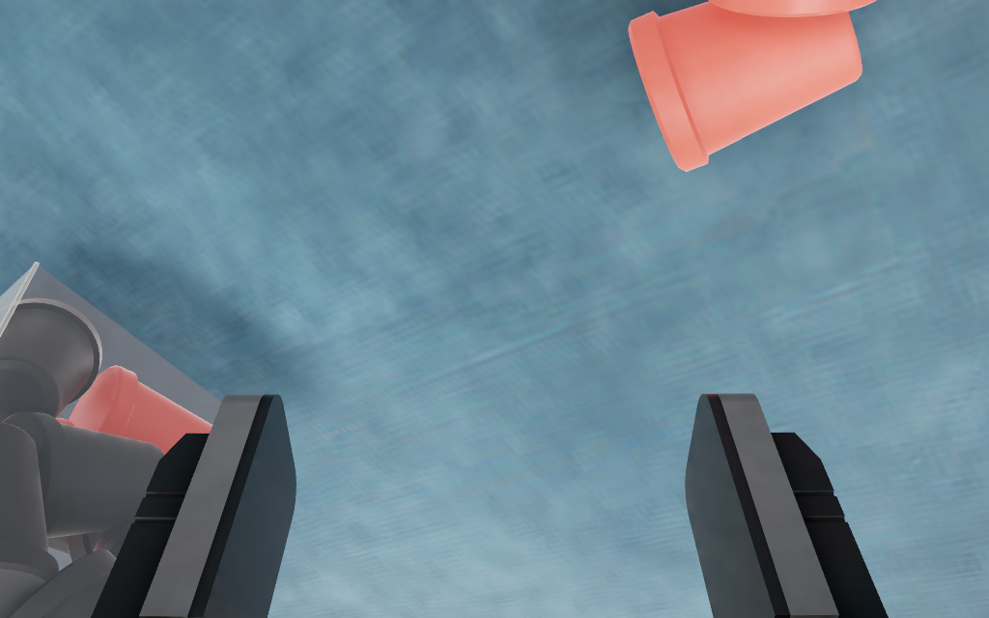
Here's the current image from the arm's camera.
[request] Are the gripper and the small red tapered container near (753, 87) aligned to within 2 cm?
[reply] no
[request] Could you tell me how far to the left or right point (748, 28) is from the fingers? Tell me briefly.
[reply] Maybe 4.3 cm right.
[request] In 3D, how far are the fingertips from point (837, 65)? Tell me briefly.
[reply] The fingertips are 8.6 cm from point (837, 65).
[request] Gripper needs to go left or right to reach point (675, 48)? Tell me briefly.
[reply] Right, that's it.
[request] How deep is the small red tapered container near (753, 87) relative to the fingertips, in the gripper's pointing direction? Tell me briefly.
[reply] 5.2 cm in the pointing direction.
